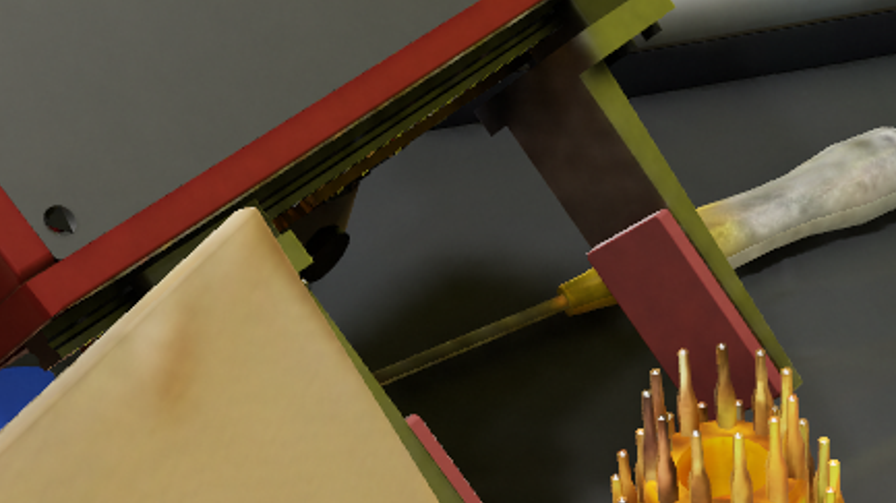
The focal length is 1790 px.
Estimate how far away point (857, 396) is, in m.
0.413
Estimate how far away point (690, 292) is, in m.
0.336
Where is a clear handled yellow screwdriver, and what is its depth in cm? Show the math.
Location: (824, 203)
Edges: (805, 161), (835, 229)
Size in the image = sqrt((835 - 805)**2 + (229 - 161)**2) = 74 px
Actual size ~ 1.9 cm
Distance = focal length * actual size / size in the image = 1790 * 1.9 / 74 = 46.0 cm
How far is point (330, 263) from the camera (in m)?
0.341
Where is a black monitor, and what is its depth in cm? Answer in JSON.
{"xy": [735, 54], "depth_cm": 53.4}
